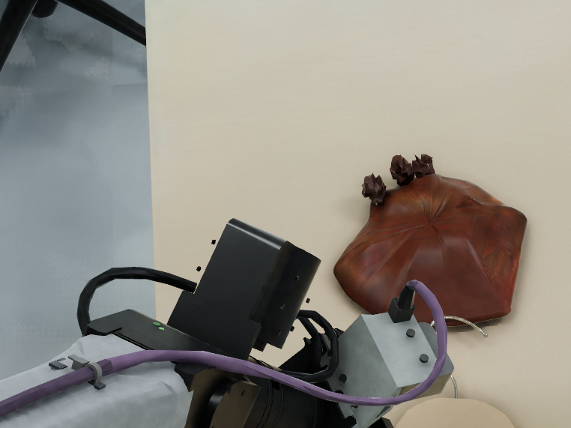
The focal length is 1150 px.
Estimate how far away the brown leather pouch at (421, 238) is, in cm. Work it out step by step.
True size ≈ 13.7 cm
Opposite edges: (362, 227), (520, 256)
Size in the image = √((520 − 362)² + (256 − 227)²) = 161 px
Depth = focal length × true size ÷ size in the image = 1150 × 13.7 ÷ 161 = 97.9 cm
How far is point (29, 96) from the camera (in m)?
2.170
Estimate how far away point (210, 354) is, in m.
0.579
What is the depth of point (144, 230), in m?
1.968
